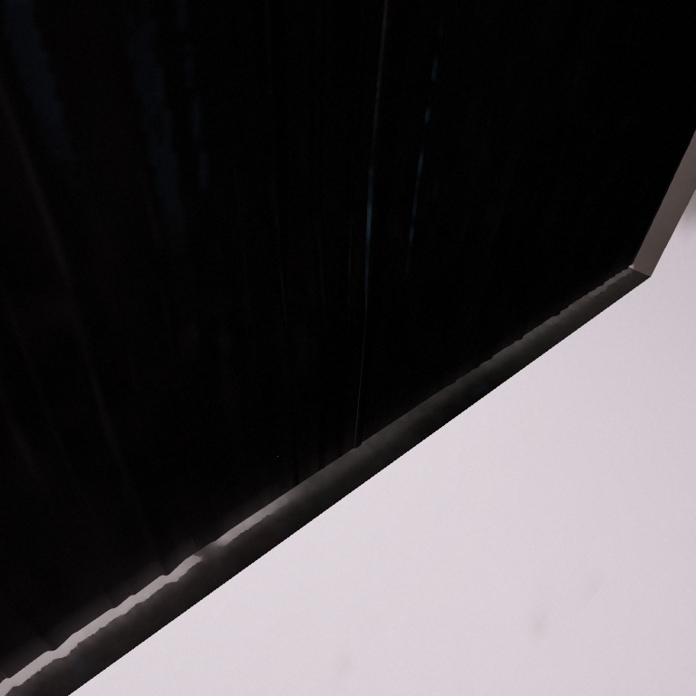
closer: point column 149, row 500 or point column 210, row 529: point column 149, row 500
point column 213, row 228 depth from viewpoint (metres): 1.04
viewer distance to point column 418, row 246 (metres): 1.54
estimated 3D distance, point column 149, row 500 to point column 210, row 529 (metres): 0.33
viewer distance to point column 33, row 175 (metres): 0.76
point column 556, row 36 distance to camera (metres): 1.42
